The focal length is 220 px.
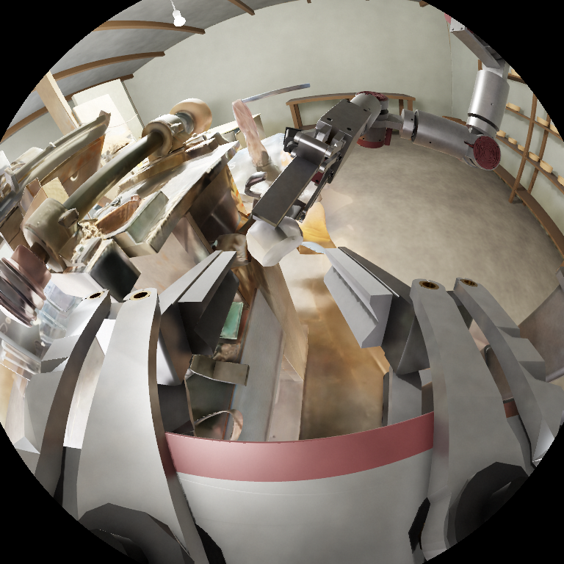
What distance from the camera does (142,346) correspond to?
2.8cm

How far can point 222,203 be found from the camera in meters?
0.43

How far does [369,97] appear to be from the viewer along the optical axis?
0.764 feet

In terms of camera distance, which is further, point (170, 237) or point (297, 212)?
point (170, 237)

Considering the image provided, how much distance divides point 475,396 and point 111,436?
0.04m

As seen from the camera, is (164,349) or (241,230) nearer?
(164,349)

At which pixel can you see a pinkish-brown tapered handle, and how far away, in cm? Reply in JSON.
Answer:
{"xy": [257, 158], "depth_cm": 70.7}

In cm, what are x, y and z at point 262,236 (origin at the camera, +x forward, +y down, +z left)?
(15.7, -3.3, 1.4)

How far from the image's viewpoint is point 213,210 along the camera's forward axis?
1.308 feet

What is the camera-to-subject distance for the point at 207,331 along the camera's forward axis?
6.7cm

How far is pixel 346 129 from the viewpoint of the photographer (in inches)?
6.86

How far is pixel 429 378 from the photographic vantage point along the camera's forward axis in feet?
3.09

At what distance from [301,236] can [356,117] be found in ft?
0.54

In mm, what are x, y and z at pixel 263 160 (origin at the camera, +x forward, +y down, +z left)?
(714, -450, 69)

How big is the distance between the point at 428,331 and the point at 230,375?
0.38 metres

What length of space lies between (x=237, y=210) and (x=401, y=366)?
0.51 metres

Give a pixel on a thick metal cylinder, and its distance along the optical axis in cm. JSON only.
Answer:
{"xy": [89, 189], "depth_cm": 22.5}

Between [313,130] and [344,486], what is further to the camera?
[313,130]

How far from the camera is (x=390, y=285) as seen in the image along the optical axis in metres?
0.06
